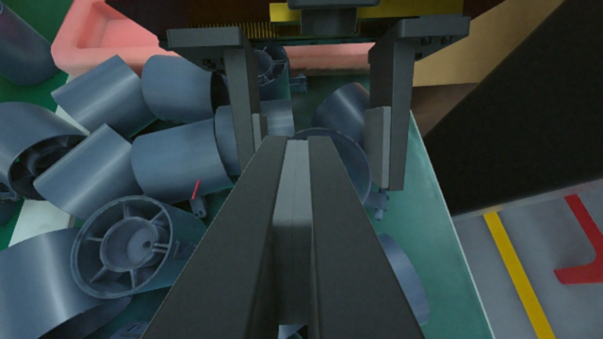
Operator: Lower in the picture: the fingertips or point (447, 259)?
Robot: point (447, 259)
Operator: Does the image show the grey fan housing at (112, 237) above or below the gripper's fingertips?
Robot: below
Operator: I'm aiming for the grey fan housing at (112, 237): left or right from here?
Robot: left
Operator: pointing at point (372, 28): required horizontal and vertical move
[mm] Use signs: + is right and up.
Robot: [35, 47]
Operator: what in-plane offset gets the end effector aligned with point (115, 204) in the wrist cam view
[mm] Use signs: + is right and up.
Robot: [-109, -43]
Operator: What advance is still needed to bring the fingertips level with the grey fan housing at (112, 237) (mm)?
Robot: 35
